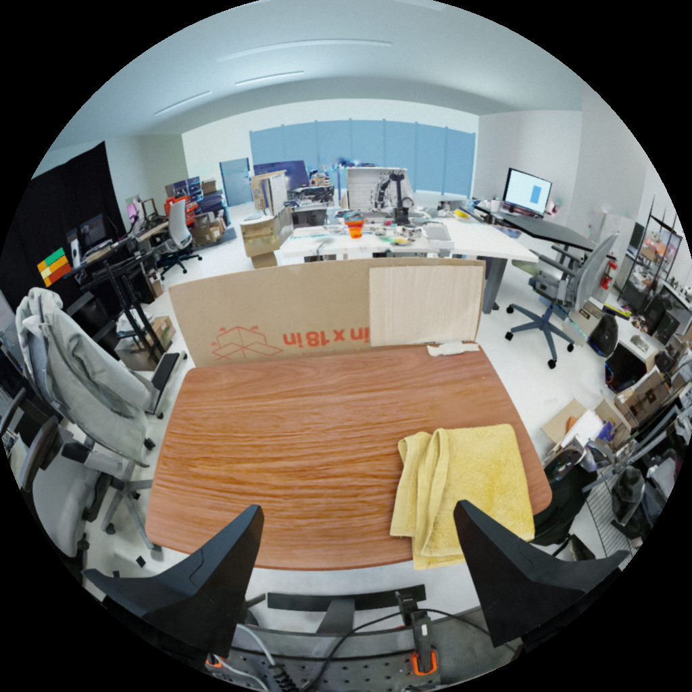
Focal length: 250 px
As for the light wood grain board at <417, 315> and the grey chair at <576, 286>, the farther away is the grey chair.
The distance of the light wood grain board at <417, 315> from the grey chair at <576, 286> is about 139.2 centimetres.
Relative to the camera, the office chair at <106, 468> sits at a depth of 44.6 centimetres.
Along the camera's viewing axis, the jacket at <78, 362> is 41.7 centimetres out.
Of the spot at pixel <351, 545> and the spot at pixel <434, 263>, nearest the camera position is the spot at pixel <351, 545>.
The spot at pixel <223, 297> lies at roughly 38.8 centimetres from the camera.
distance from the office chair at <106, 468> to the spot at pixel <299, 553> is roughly 76.9 centimetres
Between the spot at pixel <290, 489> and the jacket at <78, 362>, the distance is 75.8 centimetres.
